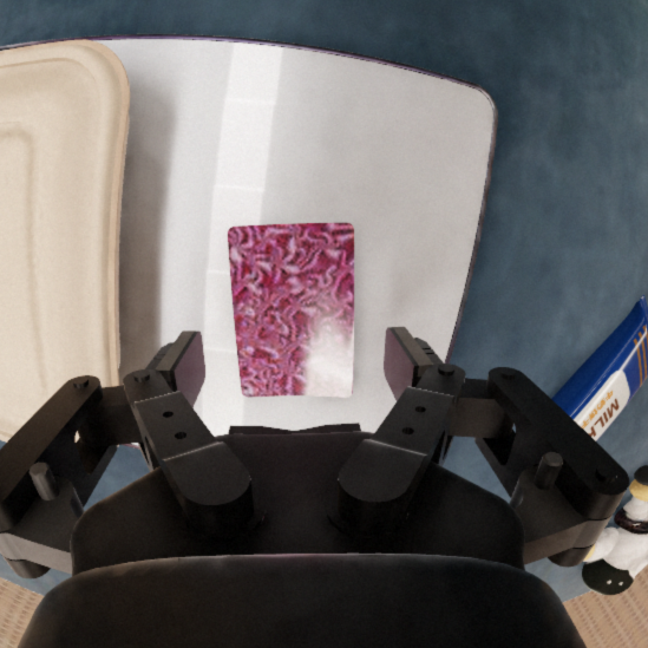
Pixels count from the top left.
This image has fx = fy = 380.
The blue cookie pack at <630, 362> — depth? 19.4 cm
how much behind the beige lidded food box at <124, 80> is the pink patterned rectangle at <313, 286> 7.4 cm
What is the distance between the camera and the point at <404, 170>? 16.1 cm
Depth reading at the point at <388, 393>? 20.2 cm
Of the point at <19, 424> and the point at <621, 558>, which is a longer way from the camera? the point at <621, 558>
